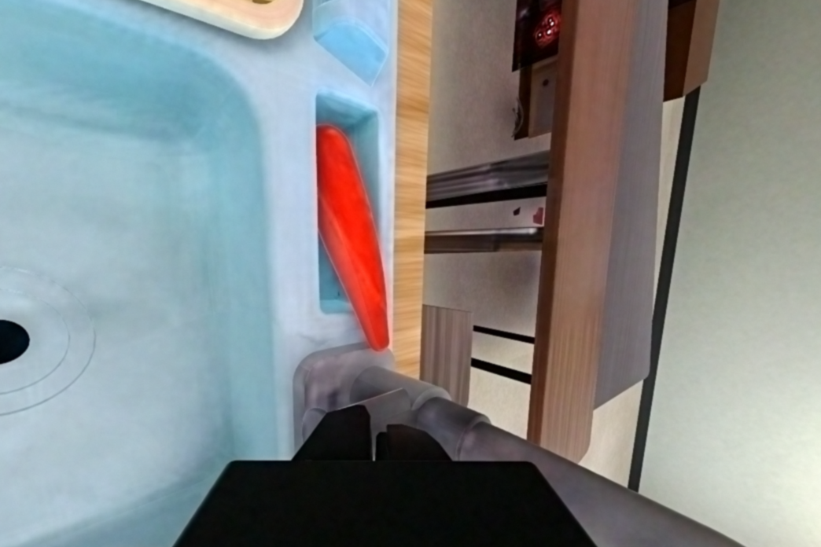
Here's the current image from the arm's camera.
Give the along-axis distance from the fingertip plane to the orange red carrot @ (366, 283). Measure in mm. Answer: 64
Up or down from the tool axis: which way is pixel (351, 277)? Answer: up
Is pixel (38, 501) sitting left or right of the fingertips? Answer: left
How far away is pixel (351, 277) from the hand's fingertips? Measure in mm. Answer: 80
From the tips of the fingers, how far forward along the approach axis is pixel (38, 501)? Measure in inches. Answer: 1.6
